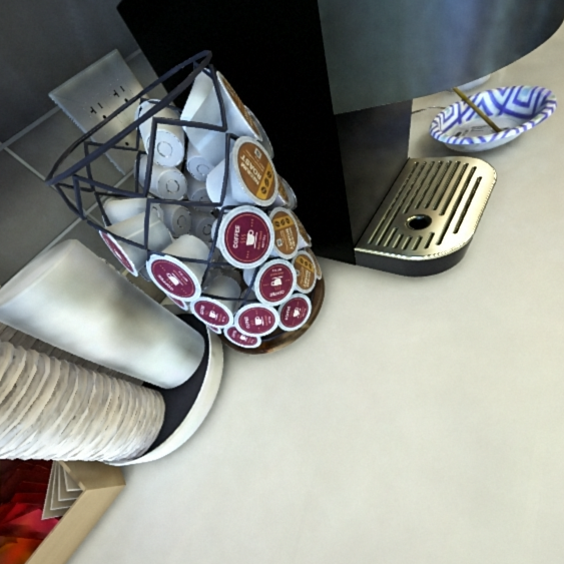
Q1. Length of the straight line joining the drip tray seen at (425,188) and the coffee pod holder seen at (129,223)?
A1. 37.6 cm

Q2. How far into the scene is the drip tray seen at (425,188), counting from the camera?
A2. 34.1 cm

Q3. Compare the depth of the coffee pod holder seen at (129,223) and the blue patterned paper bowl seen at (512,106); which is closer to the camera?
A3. the coffee pod holder

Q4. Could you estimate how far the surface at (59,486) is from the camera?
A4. 22.9 cm

